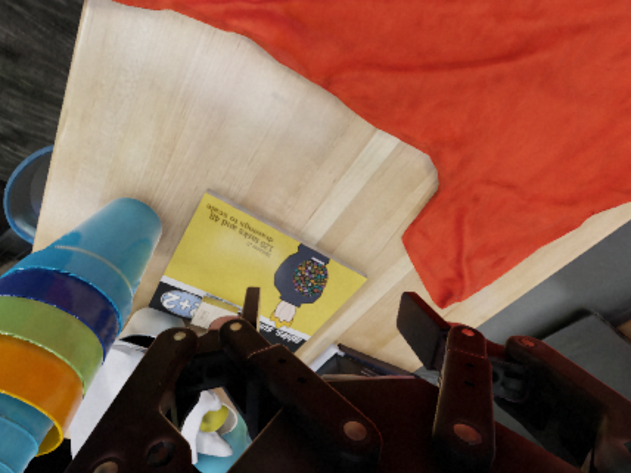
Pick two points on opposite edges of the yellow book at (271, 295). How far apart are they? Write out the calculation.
Real span ≈ 22.6 cm
Endpoints: (176, 246), (324, 322)
Span in the image = √((324 - 176)² + (322 - 246)²) = 166 px
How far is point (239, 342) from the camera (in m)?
0.101
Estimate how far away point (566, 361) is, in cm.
10.0
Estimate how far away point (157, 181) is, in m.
0.327
